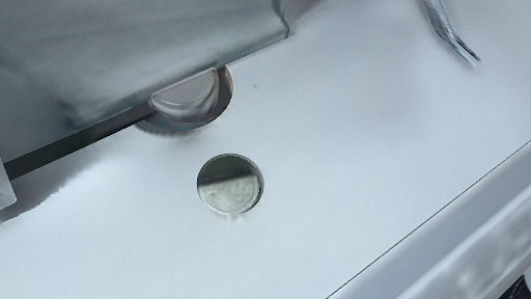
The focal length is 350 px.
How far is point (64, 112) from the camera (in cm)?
13.5
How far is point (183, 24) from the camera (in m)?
0.13
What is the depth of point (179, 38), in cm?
14.0
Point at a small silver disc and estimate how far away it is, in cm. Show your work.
Position in the image: (244, 190)
Edge pixels: (197, 184), (264, 184)
Span in the image = 264 − 197 = 67 px
Actual span ≈ 2.6 cm
Distance = focal length × actual span / span in the image = 350 × 2.6 / 67 = 13.6 cm
